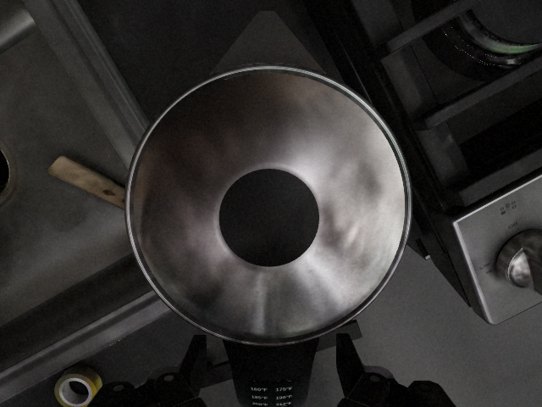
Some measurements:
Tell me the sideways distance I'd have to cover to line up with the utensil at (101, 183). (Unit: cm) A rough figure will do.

22 cm to the left

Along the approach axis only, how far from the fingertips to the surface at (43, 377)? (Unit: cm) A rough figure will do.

about 17 cm

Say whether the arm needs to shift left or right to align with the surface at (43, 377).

left

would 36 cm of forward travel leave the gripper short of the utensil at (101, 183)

no

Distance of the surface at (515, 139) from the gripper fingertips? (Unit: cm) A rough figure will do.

about 25 cm

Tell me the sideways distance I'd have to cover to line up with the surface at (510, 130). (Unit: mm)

198 mm to the right

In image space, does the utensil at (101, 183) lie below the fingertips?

no

